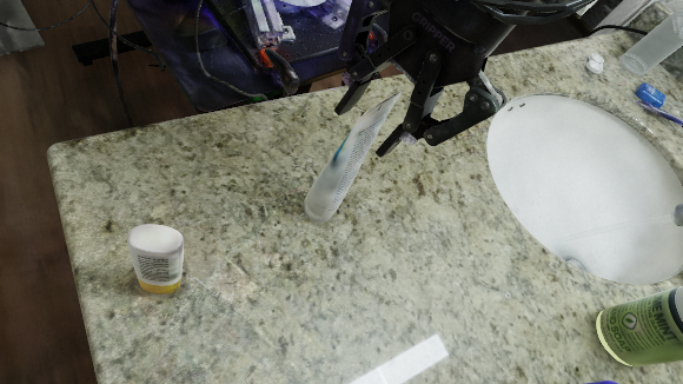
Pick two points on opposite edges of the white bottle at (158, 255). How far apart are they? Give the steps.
Physical size ≈ 3.9 cm
Opposite edges: (131, 255), (183, 255)
Size in pixels = 183 - 131 = 52 px
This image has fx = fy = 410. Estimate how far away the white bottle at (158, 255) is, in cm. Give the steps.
Distance = focal length × physical size / size in pixels = 410 × 3.9 / 52 = 30.8 cm
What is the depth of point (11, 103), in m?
1.39
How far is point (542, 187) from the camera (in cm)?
81.5
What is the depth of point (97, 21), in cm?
168.1
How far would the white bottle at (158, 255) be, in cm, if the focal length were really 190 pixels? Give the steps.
Distance = focal length × physical size / size in pixels = 190 × 3.9 / 52 = 14.2 cm
